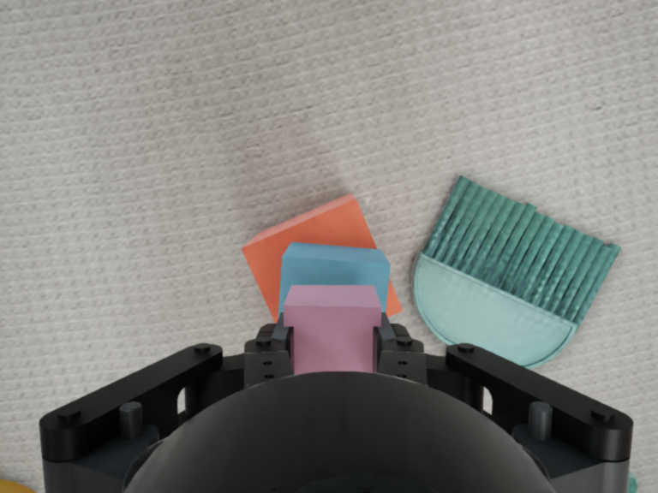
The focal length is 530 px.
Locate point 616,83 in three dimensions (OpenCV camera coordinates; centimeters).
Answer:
(18.9, -10.7, 34.7)

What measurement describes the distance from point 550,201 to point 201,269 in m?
0.243

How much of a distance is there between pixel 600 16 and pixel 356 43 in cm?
15.8

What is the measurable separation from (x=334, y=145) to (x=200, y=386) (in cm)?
22.9

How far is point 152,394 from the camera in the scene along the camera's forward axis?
0.133m

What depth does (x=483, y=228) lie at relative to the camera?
35.4 centimetres

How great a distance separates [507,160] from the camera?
354mm

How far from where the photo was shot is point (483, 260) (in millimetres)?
362

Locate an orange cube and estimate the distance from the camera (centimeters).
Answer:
(354, 232), 29.2 centimeters

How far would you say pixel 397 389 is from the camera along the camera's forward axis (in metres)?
0.073

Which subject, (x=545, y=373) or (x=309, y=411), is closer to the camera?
(x=309, y=411)

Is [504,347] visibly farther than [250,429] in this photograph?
Yes

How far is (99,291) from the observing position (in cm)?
36.9

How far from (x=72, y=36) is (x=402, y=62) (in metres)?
0.216

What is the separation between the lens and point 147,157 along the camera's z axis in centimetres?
35.5

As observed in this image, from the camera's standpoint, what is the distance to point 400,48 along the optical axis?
1.130 feet

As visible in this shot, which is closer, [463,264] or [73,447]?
[73,447]

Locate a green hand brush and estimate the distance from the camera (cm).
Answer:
(480, 295), 36.0 cm

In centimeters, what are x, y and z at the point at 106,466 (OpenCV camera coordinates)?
(-4.7, 4.7, 11.2)
